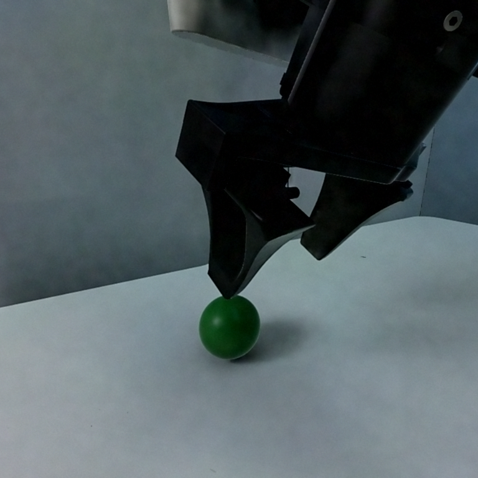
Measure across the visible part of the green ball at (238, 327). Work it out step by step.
Physical size ≈ 4.3 cm
Endpoints: (198, 327), (260, 327)
Size in the image = 260 - 198 = 62 px
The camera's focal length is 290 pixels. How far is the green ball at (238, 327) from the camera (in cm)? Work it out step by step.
Distance from the camera = focal length · physical size / size in the image = 290 · 4.3 / 62 = 20.1 cm
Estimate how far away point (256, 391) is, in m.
0.184
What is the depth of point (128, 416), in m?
0.167
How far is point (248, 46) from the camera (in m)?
0.147
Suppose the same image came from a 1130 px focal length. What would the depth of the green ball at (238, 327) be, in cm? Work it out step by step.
Distance from the camera = focal length · physical size / size in the image = 1130 · 4.3 / 62 = 78.4 cm
